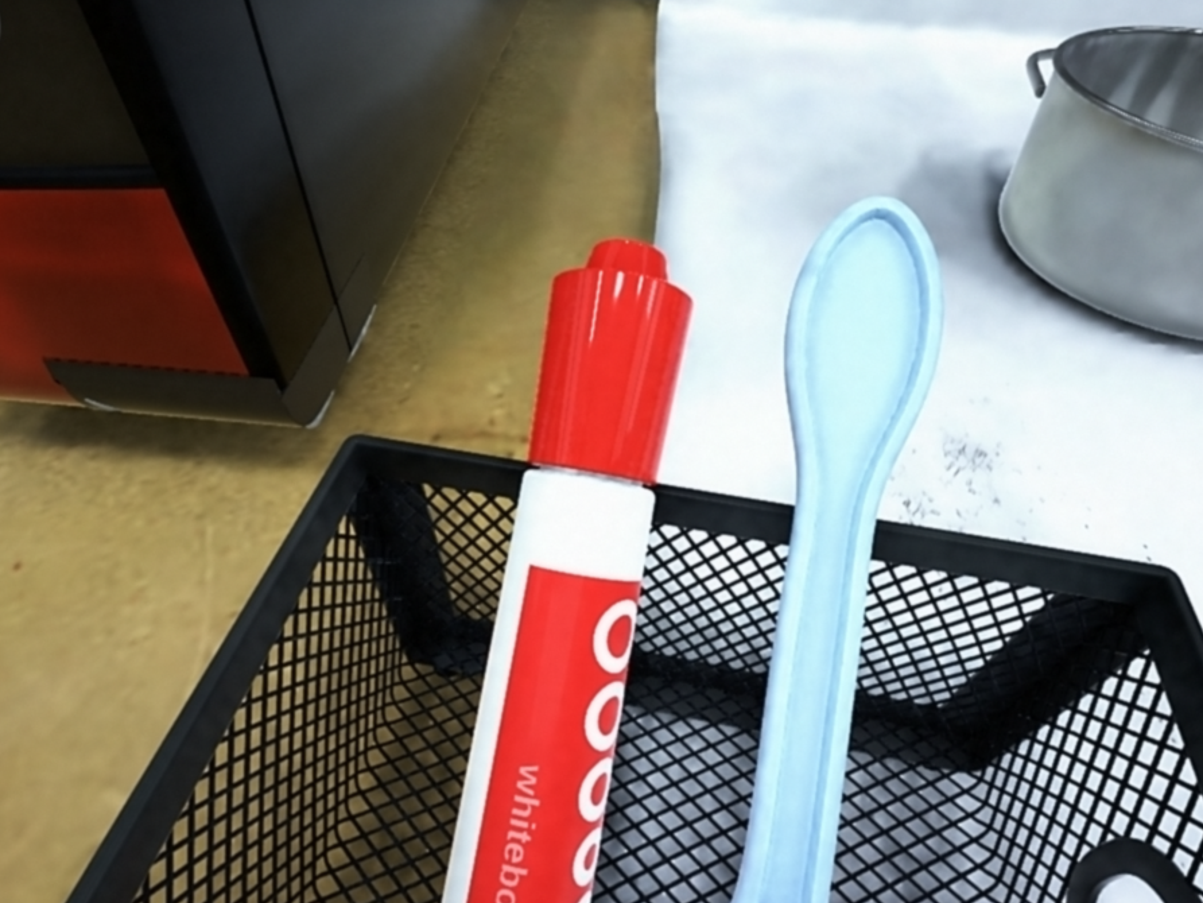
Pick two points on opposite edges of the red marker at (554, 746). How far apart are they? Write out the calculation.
True size ≈ 1.6 cm
Endpoints: (474, 731), (612, 757)
Size in pixels = √((612 − 474)² + (757 − 731)²) = 140 px
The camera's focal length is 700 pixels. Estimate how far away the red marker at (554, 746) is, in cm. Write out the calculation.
Distance from the camera = focal length × true size / size in pixels = 700 × 1.6 / 140 = 8.0 cm
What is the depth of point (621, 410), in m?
0.08
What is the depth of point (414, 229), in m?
0.26
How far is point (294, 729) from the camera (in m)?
0.10
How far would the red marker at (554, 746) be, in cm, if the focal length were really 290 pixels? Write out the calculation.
Distance from the camera = focal length × true size / size in pixels = 290 × 1.6 / 140 = 3.3 cm
